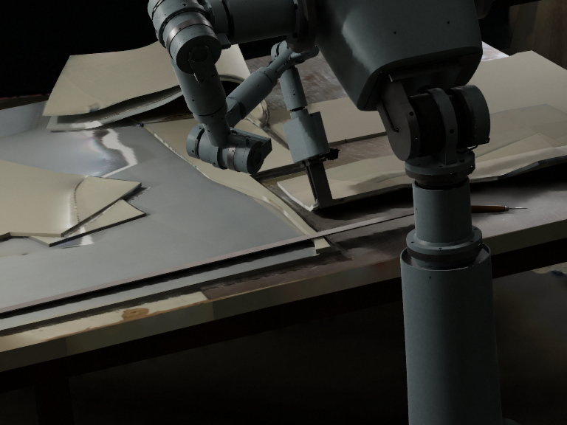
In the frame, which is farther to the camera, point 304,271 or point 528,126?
point 528,126

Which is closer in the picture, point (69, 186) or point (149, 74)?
point (69, 186)

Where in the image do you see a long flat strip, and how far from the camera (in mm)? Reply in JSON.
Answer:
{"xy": [394, 216], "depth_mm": 4405}

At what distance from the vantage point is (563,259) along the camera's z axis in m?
4.488

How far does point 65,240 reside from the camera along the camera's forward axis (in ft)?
14.711

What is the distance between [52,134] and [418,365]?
4.756 feet

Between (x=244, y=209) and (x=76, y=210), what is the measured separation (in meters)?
0.351

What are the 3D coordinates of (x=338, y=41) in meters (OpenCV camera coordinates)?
(0.096, -0.299, 3.913)

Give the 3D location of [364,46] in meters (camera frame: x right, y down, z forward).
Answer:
(0.140, -0.288, 3.867)

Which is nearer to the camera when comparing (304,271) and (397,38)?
(397,38)

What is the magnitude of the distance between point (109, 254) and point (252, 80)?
1.455 feet

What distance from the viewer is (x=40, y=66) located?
20.343ft

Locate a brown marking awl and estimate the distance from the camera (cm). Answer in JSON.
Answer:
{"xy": [481, 208], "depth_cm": 446.8}

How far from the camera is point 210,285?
423.9 centimetres

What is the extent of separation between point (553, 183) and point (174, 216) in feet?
2.564

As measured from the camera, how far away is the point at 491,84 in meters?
5.232

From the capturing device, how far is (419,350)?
157.53 inches

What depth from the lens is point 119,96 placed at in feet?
16.851

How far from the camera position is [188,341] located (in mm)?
4232
